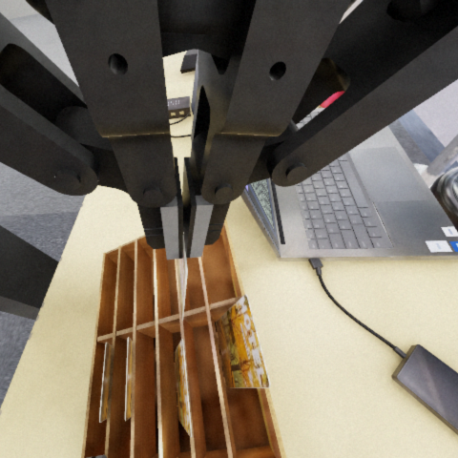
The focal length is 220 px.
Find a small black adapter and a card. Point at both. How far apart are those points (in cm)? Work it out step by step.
Small black adapter: at (457, 405), depth: about 21.6 cm
Card: at (234, 350), depth: about 17.6 cm
Difference across the image: about 23.3 cm
Depth difference = 21.6 - 17.6 = 4.0 cm
Total distance = sqrt(difference across the image^2 + depth difference^2) = sqrt(23.3^2 + 4.0^2) = 23.6 cm
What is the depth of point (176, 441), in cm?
18.5
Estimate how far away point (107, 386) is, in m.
0.190
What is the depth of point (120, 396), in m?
0.204
